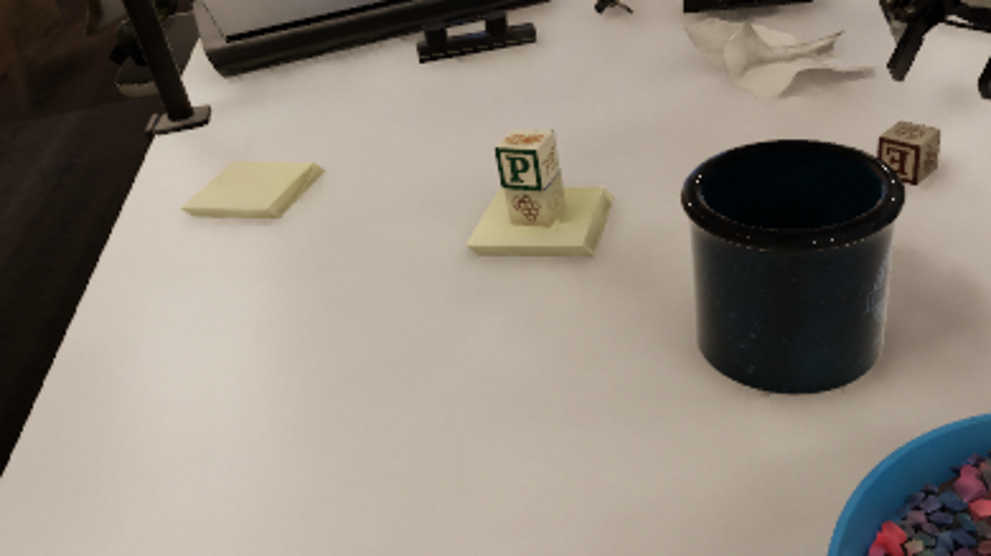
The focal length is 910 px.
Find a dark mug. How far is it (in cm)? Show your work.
Pixel: (794, 204)
Endpoints: (792, 140), (792, 393)
Size in the image = 393 − 140 = 253 px
Actual size ≈ 13.1 cm
Depth = focal length × actual size / size in the image = 910 × 13.1 / 253 = 47.1 cm
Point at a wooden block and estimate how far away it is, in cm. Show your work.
Pixel: (527, 171)
Endpoints: (496, 159), (558, 159)
Size in the image = 558 − 496 = 62 px
Actual size ≈ 4.1 cm
Depth = focal length × actual size / size in the image = 910 × 4.1 / 62 = 60.2 cm
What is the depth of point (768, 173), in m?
0.483
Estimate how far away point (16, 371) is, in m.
1.939
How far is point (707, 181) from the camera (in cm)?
46.3
